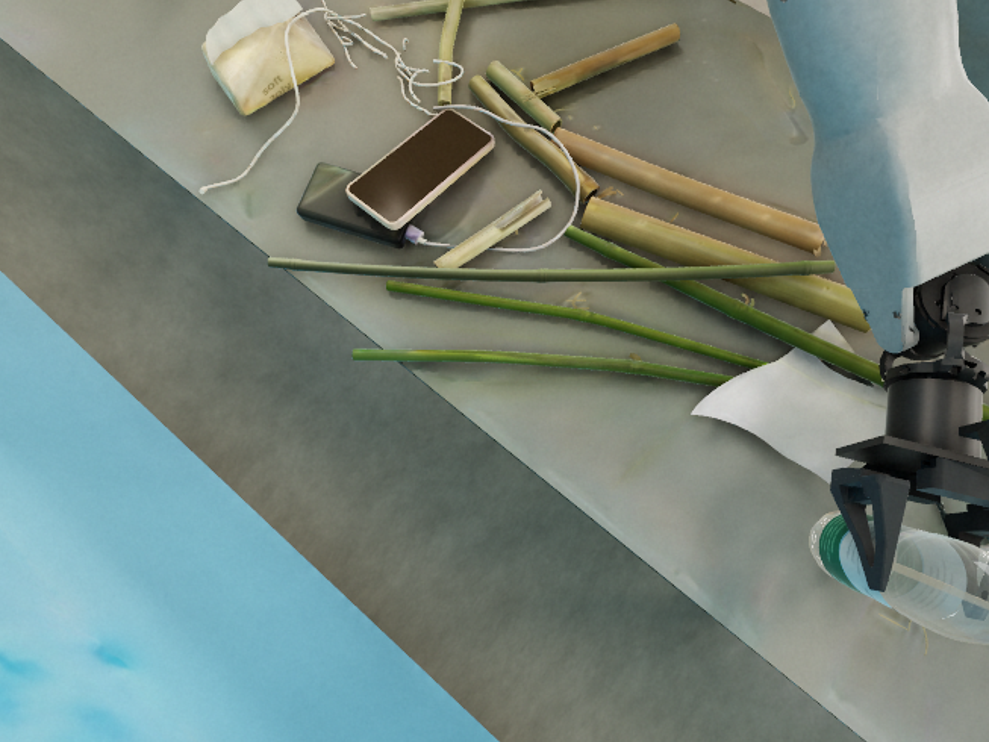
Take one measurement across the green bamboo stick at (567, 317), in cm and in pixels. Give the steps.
Actual span: about 39.4 cm
Edges: (392, 280), (752, 357)
Apparent span = sqrt((752 - 392)^2 + (357 - 280)^2) = 368 px
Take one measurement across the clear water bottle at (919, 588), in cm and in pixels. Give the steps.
Actual span: about 5.8 cm
Edges: (909, 619), (937, 534)
Apparent span = sqrt((937 - 909)^2 + (619 - 534)^2) = 89 px
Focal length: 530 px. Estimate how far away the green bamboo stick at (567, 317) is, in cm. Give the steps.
Depth = focal length * actual span / apparent span = 530 * 39.4 / 368 = 56.7 cm
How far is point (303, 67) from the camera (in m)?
0.660
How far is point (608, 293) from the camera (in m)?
0.590
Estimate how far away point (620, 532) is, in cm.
51.4
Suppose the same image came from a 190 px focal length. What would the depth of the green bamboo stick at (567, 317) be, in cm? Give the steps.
Depth = focal length * actual span / apparent span = 190 * 39.4 / 368 = 20.3 cm
